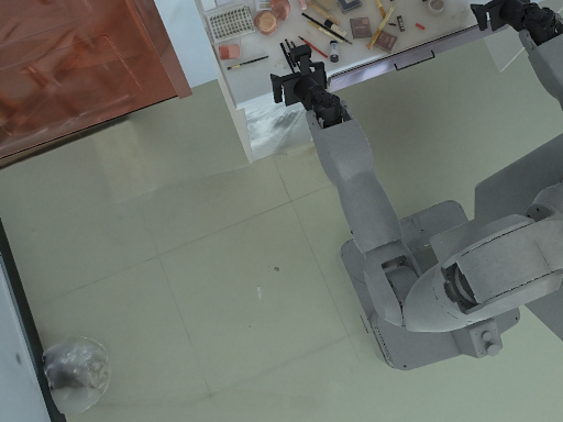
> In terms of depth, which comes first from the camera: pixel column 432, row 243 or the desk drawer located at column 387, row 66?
pixel column 432, row 243
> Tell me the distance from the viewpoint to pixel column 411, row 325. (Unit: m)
1.10
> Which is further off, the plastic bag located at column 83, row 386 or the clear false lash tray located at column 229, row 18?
plastic bag
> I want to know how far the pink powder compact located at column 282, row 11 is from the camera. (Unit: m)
1.72
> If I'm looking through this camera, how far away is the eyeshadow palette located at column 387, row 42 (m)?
1.73
